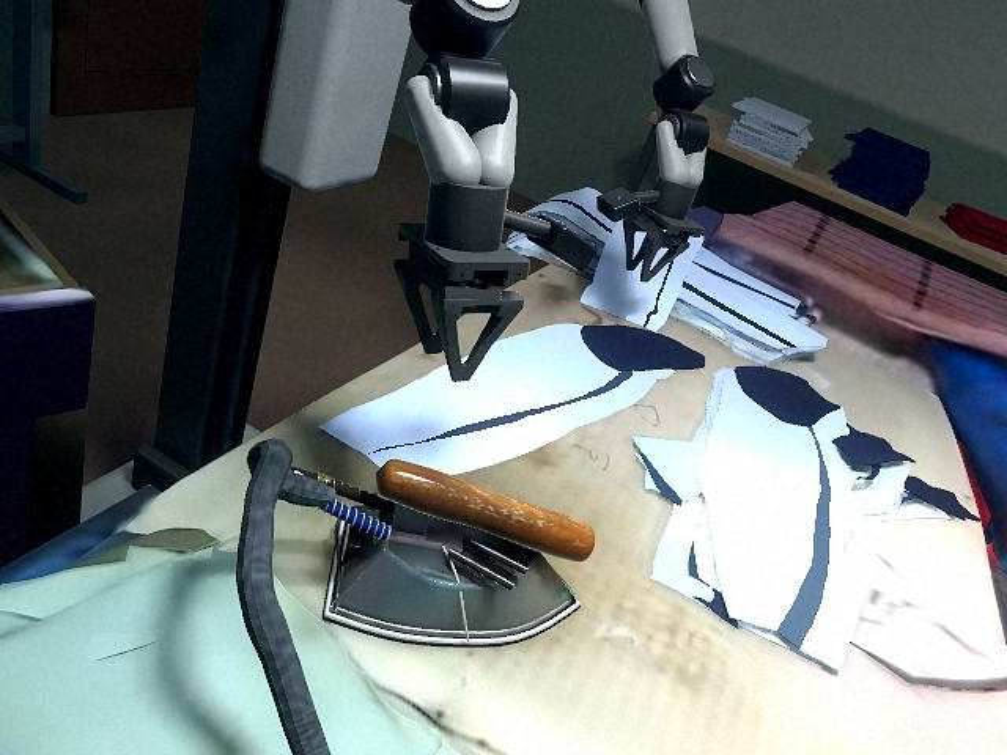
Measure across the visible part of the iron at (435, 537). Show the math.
Actual span ≈ 12.6 cm
Edge pixels: (410, 643), (450, 475)
Apparent span = sqrt((450 - 410)^2 + (643 - 475)^2) = 173 px
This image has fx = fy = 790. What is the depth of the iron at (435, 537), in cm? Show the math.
Depth = focal length * actual span / apparent span = 790 * 12.6 / 173 = 57.5 cm
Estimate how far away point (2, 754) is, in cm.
38.3
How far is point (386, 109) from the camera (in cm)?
106.9
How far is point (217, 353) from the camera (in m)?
1.229
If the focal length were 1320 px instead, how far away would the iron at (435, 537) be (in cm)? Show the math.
Depth = focal length * actual span / apparent span = 1320 * 12.6 / 173 = 96.1 cm
